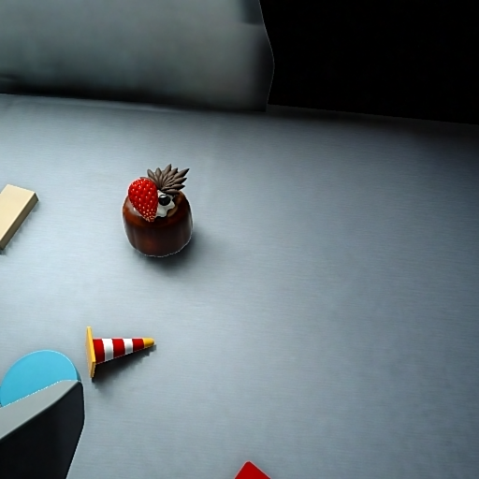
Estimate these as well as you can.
To face the spot at pixel [464, 192] head-on, the hand should translate 8 in to the right and 0 in up.
The lateral correction needed for the spot at pixel [123, 265] is to the left.
Looking down the gripper's axis, the fingertips are behind the spot at pixel [464, 192] by 15 in.
The gap from the gripper tips to the spot at pixel [282, 443] is around 10 in.
